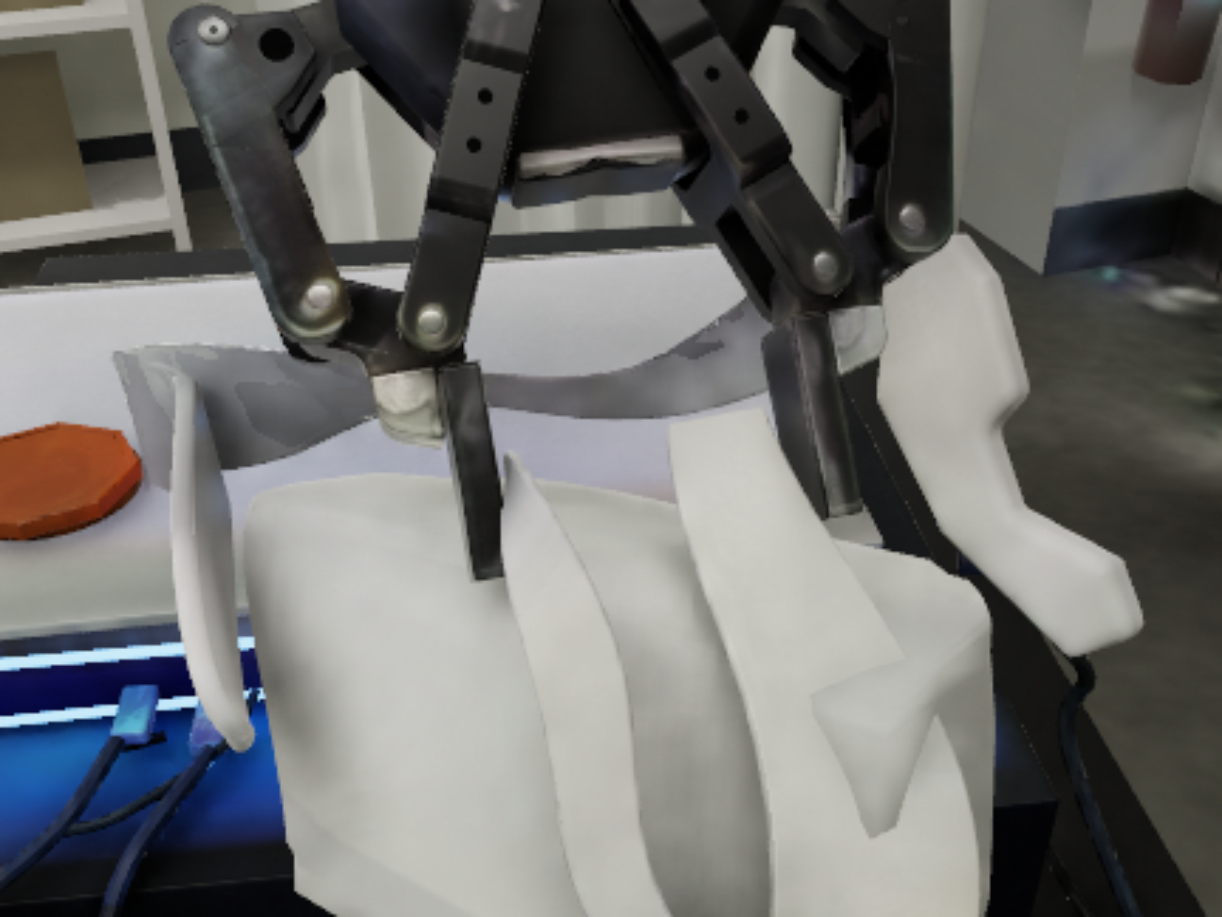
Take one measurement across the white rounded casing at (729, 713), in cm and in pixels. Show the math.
Physical size ≈ 15.0 cm
Opposite edges: (268, 713), (995, 713)
Apparent size = 995 − 268 = 727 px
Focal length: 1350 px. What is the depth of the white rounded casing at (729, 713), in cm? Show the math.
Distance = focal length × physical size / apparent size = 1350 × 15.0 / 727 = 27.9 cm
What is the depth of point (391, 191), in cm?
173.3
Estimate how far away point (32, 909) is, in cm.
40.2
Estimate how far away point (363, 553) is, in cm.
27.1
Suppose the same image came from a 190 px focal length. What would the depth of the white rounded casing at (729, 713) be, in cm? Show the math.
Distance = focal length × physical size / apparent size = 190 × 15.0 / 727 = 3.9 cm
